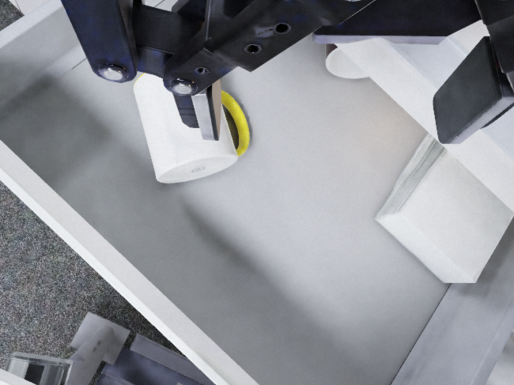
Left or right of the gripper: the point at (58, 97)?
left
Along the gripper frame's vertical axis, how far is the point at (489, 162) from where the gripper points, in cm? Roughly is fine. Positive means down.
-6
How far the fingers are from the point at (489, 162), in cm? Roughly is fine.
29
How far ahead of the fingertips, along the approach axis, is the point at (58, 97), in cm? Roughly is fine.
20
